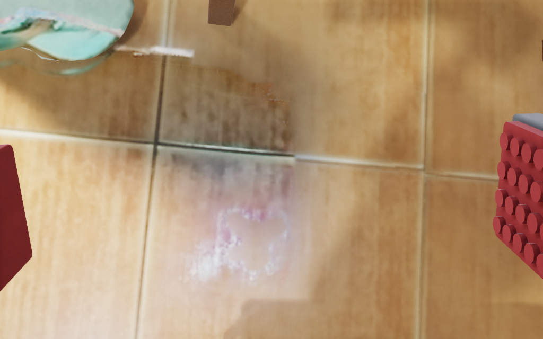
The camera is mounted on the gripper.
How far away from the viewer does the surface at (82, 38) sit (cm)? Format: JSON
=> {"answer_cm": 82.9}
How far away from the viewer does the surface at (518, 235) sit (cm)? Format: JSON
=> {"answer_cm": 8.6}
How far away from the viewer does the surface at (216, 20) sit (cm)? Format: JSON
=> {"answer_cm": 92.2}
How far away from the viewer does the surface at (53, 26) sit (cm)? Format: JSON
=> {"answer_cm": 81.3}
